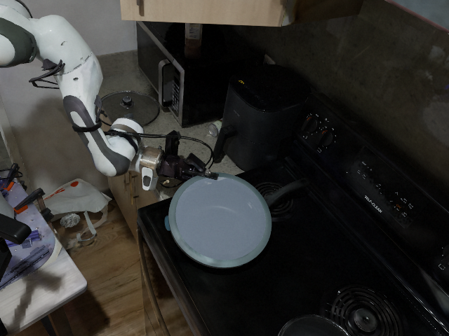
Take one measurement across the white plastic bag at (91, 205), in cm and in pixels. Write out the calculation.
Real size: about 26.5 cm
Opposite edges: (61, 219), (109, 197)
Size in the image = sqrt((109 - 61)^2 + (219 - 197)^2) = 53 px
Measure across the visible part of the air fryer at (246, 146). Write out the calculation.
Real size: about 22.4 cm
Opposite edges: (218, 136), (276, 157)
Size in the image = sqrt((276 - 218)^2 + (157 - 136)^2) = 62 px
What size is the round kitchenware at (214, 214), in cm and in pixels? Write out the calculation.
Real size: about 28.9 cm
Opposite edges: (183, 183), (256, 256)
Size in the image = sqrt((256 - 183)^2 + (256 - 183)^2) = 103 px
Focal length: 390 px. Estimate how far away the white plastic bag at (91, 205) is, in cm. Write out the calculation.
Depth = focal length * real size / size in the image = 390 * 26.5 / 53 = 195.0 cm
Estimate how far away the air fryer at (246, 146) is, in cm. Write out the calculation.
Depth = focal length * real size / size in the image = 390 * 22.4 / 62 = 140.9 cm
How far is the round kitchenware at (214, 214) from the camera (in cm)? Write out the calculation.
Depth = focal length * real size / size in the image = 390 * 28.9 / 103 = 109.4 cm
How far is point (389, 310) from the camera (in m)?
1.036
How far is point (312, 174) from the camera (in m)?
1.333
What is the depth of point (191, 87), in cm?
144.8
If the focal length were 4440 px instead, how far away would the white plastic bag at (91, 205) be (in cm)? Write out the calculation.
Depth = focal length * real size / size in the image = 4440 * 26.5 / 53 = 2220.0 cm
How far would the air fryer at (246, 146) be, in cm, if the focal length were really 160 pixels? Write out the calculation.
Depth = focal length * real size / size in the image = 160 * 22.4 / 62 = 57.8 cm
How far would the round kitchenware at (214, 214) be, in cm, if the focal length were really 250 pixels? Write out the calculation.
Depth = focal length * real size / size in the image = 250 * 28.9 / 103 = 70.1 cm
